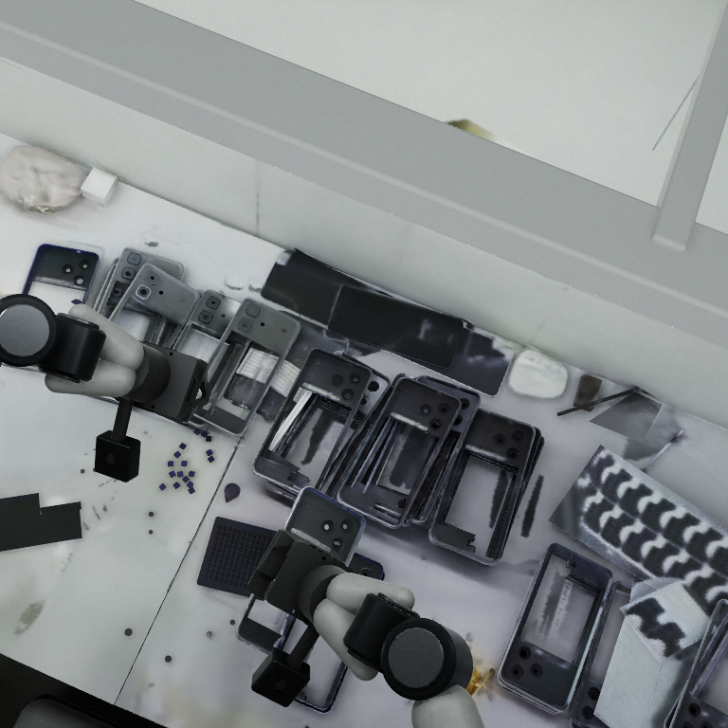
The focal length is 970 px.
Q1. the depth at the spot at pixel 215,21 in meters? Roughly is fine. Leave out the unit.
A1. 0.97

Q2. Judging from the image, how far is the spot at pixel 177,432 from the spot at pixel 427,637 in meters? Roughly is fine. Leave out the unit.
A2. 0.53

Q3. Can you tell how far the spot at pixel 177,432 is from the camera in meters? Roughly is fine. Leave out the unit.
A3. 1.20

Q4. How far is it from the spot at pixel 136,690 over to the spot at pixel 608,697 in meters? Roughly is fine. Leave out the unit.
A4. 0.53

Q5. From the camera, how far is the spot at pixel 608,697 in meters? Roughly is fine. Leave out the unit.
A5. 1.11

Q6. depth from camera for the spot at pixel 313,26
Give it in meters. Roughly is fine. Leave out the unit.
A6. 0.92

